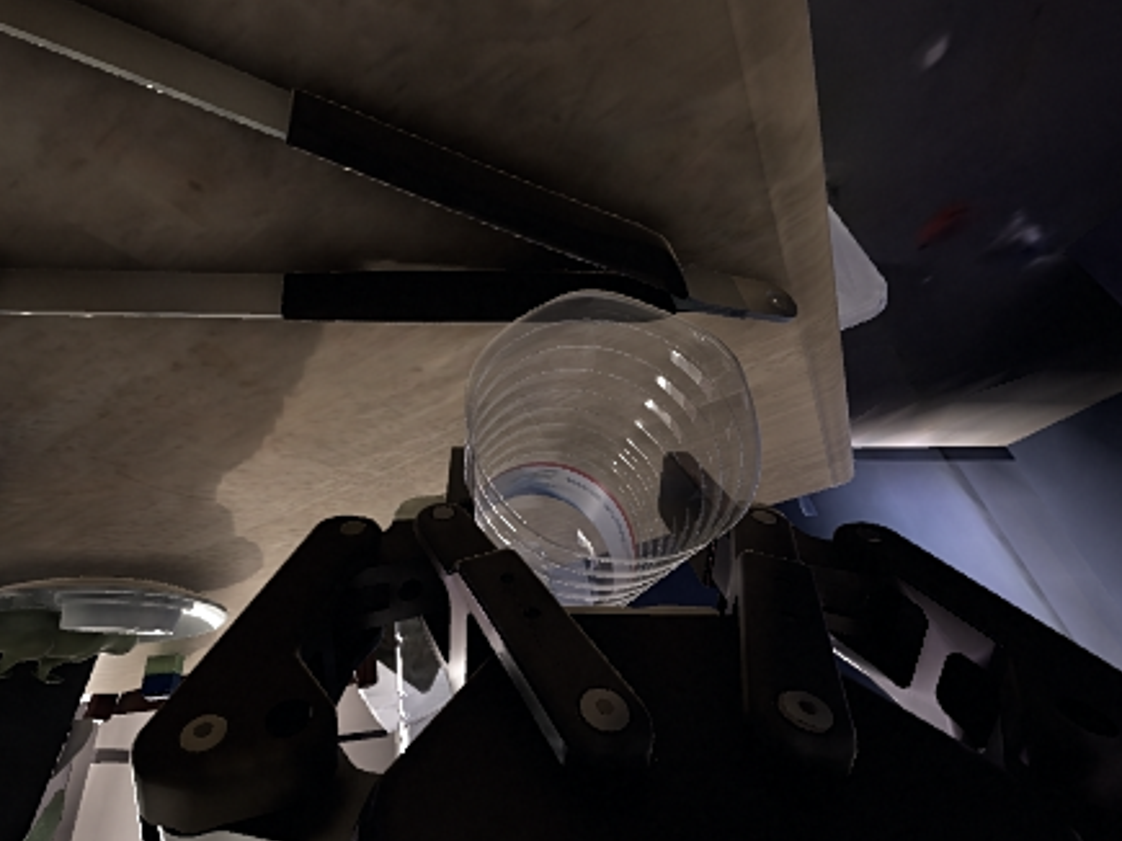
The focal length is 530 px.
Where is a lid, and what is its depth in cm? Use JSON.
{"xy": [130, 617], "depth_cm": 35.3}
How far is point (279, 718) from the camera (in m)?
0.070
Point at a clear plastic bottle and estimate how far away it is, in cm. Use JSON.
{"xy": [648, 455], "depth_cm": 10.0}
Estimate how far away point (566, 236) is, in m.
0.144
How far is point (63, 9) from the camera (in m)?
0.099
